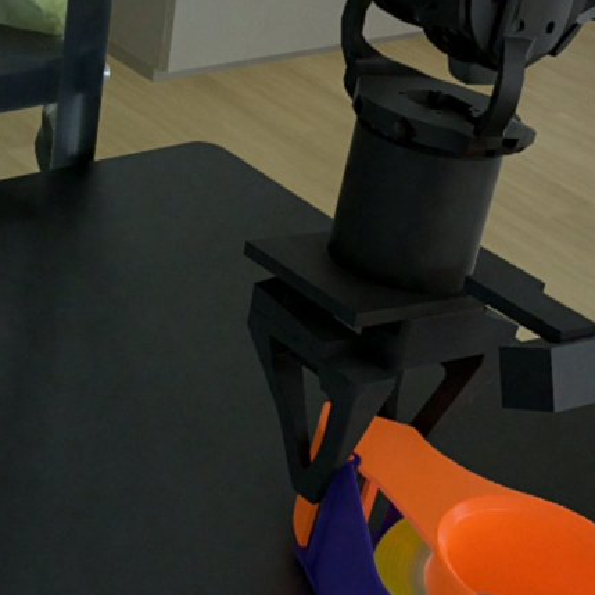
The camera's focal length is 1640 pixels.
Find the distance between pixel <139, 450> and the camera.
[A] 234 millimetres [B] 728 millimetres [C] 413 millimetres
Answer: [B]
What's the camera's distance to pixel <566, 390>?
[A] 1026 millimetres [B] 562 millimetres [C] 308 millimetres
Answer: [B]
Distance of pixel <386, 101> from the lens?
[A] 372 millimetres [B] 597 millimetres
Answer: [B]
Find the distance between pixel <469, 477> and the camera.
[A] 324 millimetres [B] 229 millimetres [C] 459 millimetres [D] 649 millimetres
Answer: [D]
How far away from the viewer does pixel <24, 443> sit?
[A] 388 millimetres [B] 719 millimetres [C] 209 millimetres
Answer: [B]
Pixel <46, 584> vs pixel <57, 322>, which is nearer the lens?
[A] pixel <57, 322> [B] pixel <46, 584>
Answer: [B]
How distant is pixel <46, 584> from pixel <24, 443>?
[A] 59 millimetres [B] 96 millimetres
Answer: [B]
